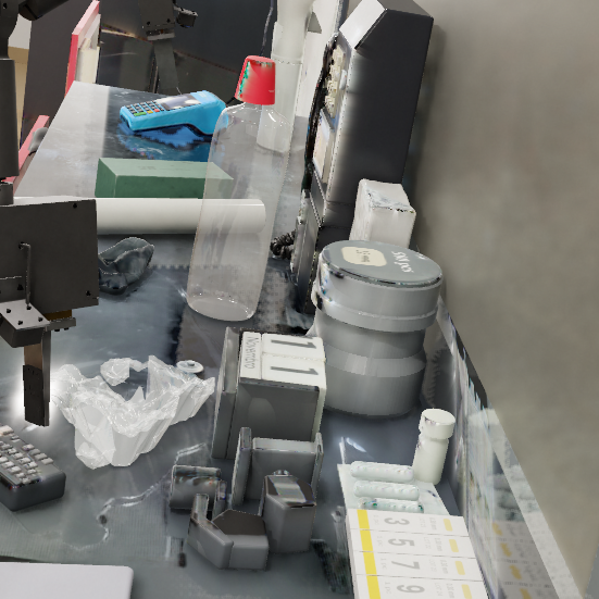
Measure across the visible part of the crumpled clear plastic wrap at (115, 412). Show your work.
Actual span ≈ 11.5 cm
Edge pixels: (65, 417), (203, 404)
Apparent span = sqrt((203 - 65)^2 + (417 - 404)^2) = 139 px
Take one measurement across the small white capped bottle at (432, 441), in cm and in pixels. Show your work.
Actual span ≈ 6.3 cm
Edge pixels: (424, 482), (440, 409)
Apparent span = sqrt((440 - 424)^2 + (482 - 409)^2) = 75 px
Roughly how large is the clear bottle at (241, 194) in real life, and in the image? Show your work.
Actual span ≈ 23.1 cm
Edge pixels: (220, 319), (257, 104)
Apparent span = sqrt((257 - 220)^2 + (319 - 104)^2) = 218 px
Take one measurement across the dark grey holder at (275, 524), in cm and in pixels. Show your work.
Actual span ≈ 11.3 cm
Edge pixels: (168, 493), (316, 504)
Apparent span = sqrt((316 - 168)^2 + (504 - 493)^2) = 148 px
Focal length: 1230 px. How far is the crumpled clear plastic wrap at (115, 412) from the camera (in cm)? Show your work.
Distance = focal length * actual span / apparent span = 1230 * 11.5 / 139 = 101.8 cm
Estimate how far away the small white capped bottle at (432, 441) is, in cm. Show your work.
Distance = focal length * actual span / apparent span = 1230 * 6.3 / 75 = 103.3 cm
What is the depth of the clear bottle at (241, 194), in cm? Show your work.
Distance = focal length * actual span / apparent span = 1230 * 23.1 / 218 = 130.3 cm
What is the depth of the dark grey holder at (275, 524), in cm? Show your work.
Distance = focal length * actual span / apparent span = 1230 * 11.3 / 148 = 93.9 cm
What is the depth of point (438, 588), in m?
0.88
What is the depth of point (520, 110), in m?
0.98
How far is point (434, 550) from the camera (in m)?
0.92
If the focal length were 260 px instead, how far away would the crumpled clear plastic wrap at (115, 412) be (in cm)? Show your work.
Distance = focal length * actual span / apparent span = 260 * 11.5 / 139 = 21.5 cm
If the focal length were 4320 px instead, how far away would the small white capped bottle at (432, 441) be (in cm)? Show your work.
Distance = focal length * actual span / apparent span = 4320 * 6.3 / 75 = 362.9 cm
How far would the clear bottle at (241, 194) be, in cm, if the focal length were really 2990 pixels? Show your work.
Distance = focal length * actual span / apparent span = 2990 * 23.1 / 218 = 316.8 cm
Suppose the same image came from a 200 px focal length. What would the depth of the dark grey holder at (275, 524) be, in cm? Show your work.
Distance = focal length * actual span / apparent span = 200 * 11.3 / 148 = 15.3 cm
